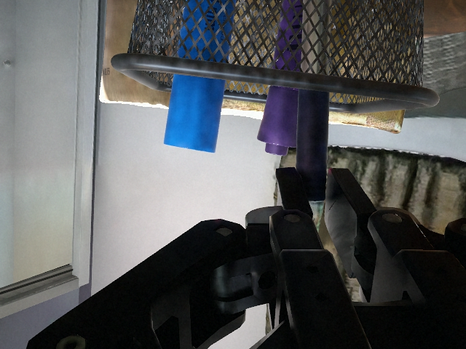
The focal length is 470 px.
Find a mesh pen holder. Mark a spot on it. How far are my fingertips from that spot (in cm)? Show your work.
Where the fingertips would meet: pixel (309, 194), depth: about 17.0 cm
Mesh pen holder: pixel (387, 91), depth: about 13.0 cm
Ahead = object depth - fingertip depth = 13.0 - 17.0 = -4.0 cm
Right of the fingertips: about 1.5 cm
Down from the fingertips: about -3.0 cm
Straight-line distance = sqrt(ahead^2 + right^2 + down^2) = sqrt((-4.0)^2 + 1.5^2 + (-3.0)^2) = 5.2 cm
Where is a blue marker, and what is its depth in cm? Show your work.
Position in the image: (202, 95)
Opposite edges: (169, 109), (220, 116)
Span in pixels = sqrt((220 - 169)^2 + (116 - 109)^2) = 51 px
Actual span: about 1.8 cm
Distance from the camera = focal length * actual span / span in pixels = 470 * 1.8 / 51 = 16.6 cm
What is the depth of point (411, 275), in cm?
9.6
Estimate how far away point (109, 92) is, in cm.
44.8
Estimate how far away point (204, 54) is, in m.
0.16
